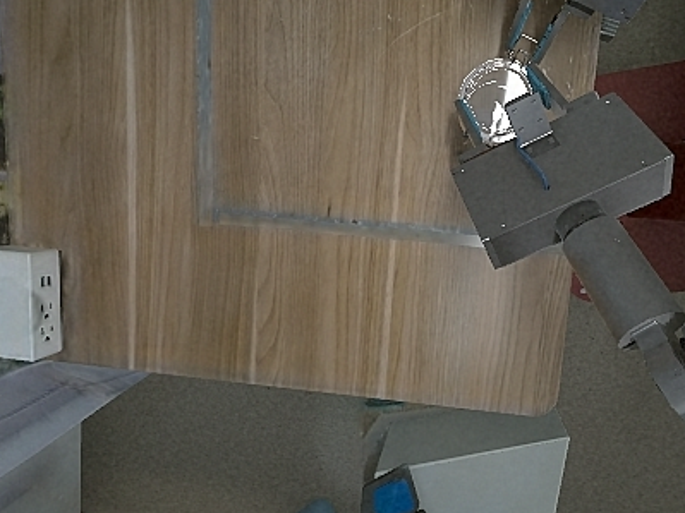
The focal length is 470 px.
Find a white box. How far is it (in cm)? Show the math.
Location: (23, 326)
Opposite edges: (21, 245), (21, 360)
Size in pixels = 360 - 245 = 115 px
True size ≈ 14.6 cm
Depth = focal length × true size / size in pixels = 470 × 14.6 / 115 = 59.7 cm
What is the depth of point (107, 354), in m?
0.632
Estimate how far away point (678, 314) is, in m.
0.276
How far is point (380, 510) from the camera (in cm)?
123.9
